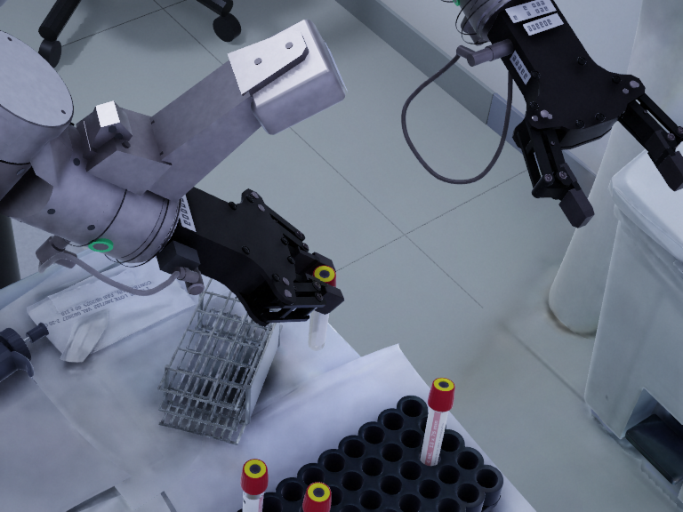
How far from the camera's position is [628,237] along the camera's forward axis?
1574 mm

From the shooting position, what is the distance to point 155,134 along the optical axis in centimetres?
65.8

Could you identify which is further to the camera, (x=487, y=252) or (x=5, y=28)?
(x=5, y=28)

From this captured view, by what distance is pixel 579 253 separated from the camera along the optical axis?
6.247 feet

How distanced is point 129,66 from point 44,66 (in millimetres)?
1751

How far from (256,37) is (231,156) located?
345 mm

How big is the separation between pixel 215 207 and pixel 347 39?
1.772 metres

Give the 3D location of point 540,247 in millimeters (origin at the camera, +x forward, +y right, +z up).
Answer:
(2105, 337, 14)

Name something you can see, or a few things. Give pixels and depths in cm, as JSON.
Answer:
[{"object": "dark grey pipette", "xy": [15, 360], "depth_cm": 85.2}, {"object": "grey wire rack", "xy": [250, 390], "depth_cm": 83.3}, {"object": "red capped tube", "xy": [321, 492], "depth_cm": 73.3}, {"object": "torn strip", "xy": [85, 330], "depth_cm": 89.7}, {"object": "white pouch", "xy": [172, 298], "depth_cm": 93.0}]

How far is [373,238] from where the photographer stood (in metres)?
2.087

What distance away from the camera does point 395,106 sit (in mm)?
2325

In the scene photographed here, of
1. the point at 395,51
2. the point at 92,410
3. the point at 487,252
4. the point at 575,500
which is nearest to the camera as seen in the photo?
the point at 92,410

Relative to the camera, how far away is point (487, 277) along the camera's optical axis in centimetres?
204.8

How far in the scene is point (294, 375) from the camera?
0.894 metres

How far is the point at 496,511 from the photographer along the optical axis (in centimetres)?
83.2

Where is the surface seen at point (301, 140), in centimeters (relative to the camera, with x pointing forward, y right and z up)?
(223.9, -7.1, 20.7)

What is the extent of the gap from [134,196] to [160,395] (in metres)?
0.251

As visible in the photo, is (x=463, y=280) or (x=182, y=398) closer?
(x=182, y=398)
